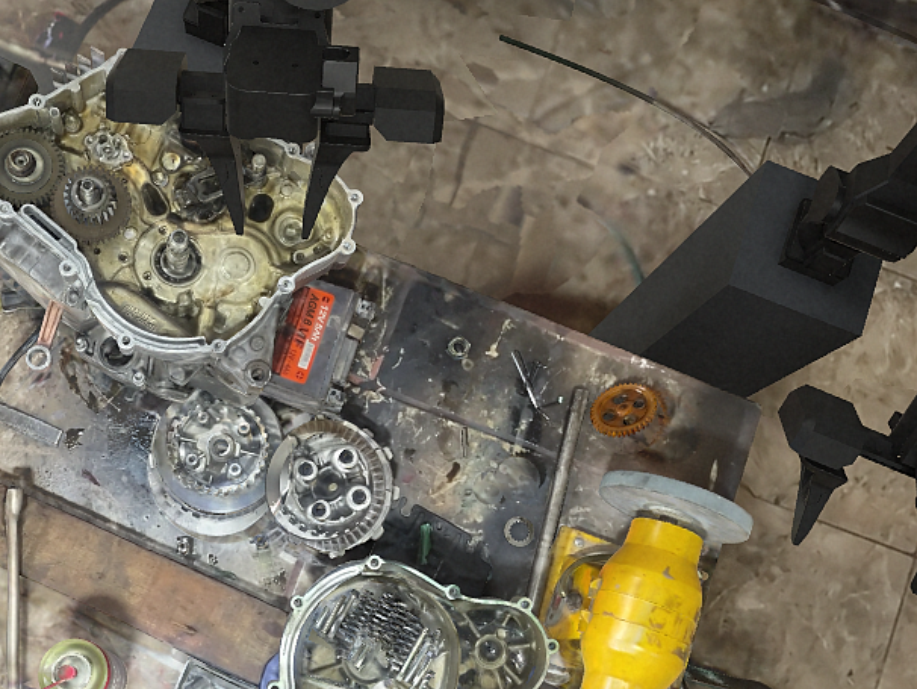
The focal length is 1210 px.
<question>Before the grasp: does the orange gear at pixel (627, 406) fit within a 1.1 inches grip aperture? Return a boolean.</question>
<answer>false</answer>
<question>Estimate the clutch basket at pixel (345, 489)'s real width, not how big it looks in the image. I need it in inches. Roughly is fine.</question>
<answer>4 inches</answer>
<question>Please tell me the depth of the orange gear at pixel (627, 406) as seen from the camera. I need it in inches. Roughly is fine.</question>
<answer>43 inches</answer>
